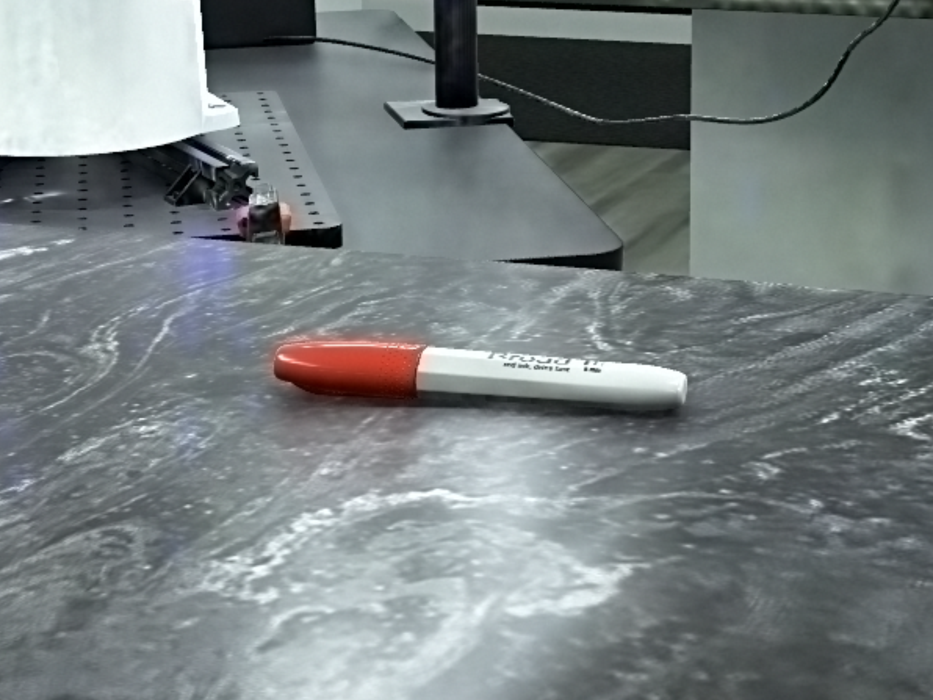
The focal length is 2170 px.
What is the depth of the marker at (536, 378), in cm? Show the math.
Real size ≈ 8.9 cm
Opposite edges: (416, 372), (687, 387)
Size in the image = √((687 − 416)² + (387 − 372)²) = 271 px
Distance = focal length × real size / size in the image = 2170 × 8.9 / 271 = 71.3 cm
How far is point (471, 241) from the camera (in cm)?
120.5
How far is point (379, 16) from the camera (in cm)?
209.9
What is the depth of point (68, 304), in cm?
84.5
